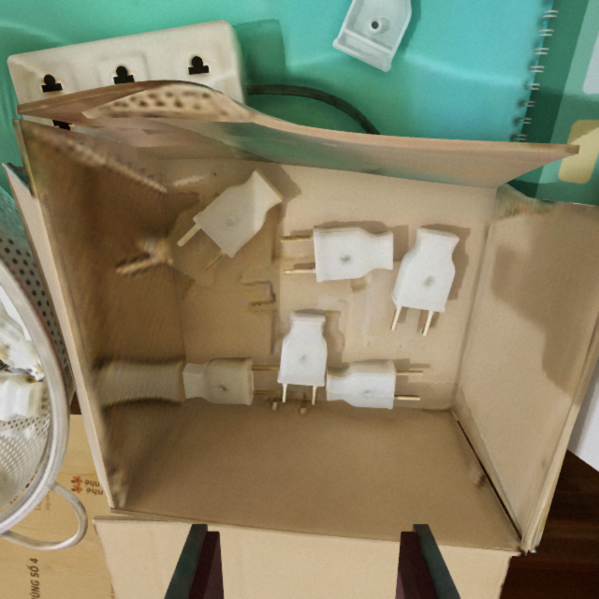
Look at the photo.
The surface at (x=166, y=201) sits 22.7 cm from the camera.
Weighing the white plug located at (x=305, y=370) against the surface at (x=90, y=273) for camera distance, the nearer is the surface at (x=90, y=273).
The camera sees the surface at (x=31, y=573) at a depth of 79.4 cm.
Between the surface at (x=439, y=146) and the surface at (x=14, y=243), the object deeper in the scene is the surface at (x=14, y=243).
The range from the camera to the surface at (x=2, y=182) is 22.8 cm.
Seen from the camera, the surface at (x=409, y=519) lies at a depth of 19.4 cm.
